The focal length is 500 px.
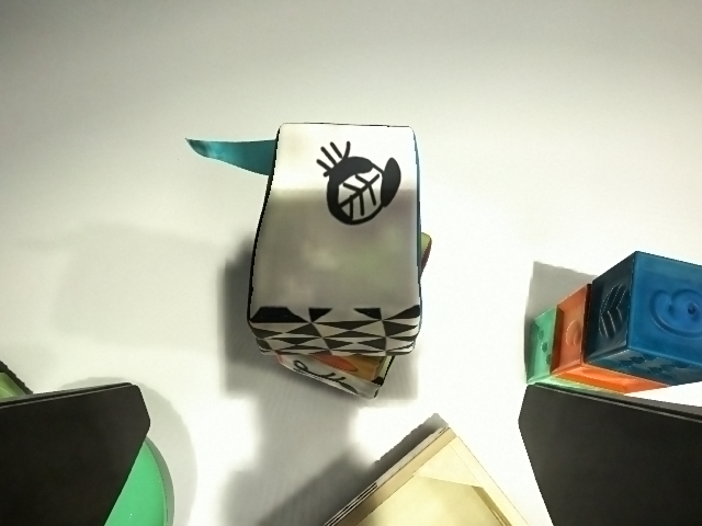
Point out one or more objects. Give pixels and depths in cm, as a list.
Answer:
- soft toy block [350, 194]: 19.0 cm
- blue cube [663, 320]: 25.0 cm
- orange cube [576, 322]: 32.3 cm

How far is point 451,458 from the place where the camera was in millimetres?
328

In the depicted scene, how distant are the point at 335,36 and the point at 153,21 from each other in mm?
192

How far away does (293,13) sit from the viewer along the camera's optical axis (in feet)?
1.72

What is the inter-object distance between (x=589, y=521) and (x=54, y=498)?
77mm

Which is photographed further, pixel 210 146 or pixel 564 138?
pixel 564 138

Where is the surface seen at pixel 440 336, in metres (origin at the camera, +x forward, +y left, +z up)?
(0.409, -0.074, -0.061)

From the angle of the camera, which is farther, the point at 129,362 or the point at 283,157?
the point at 129,362

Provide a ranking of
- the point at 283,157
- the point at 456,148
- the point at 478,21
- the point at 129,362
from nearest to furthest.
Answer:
1. the point at 283,157
2. the point at 129,362
3. the point at 456,148
4. the point at 478,21

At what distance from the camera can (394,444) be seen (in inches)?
15.06

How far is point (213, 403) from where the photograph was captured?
0.40 meters

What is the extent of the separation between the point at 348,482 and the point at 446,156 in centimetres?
29.6

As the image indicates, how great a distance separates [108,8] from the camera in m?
0.53

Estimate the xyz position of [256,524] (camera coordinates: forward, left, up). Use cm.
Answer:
(36.7, 7.0, -19.2)

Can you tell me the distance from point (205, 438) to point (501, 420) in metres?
0.23

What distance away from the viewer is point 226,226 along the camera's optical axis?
44.6cm

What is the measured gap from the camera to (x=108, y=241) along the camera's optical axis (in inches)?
17.44

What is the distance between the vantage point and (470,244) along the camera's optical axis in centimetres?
43.5
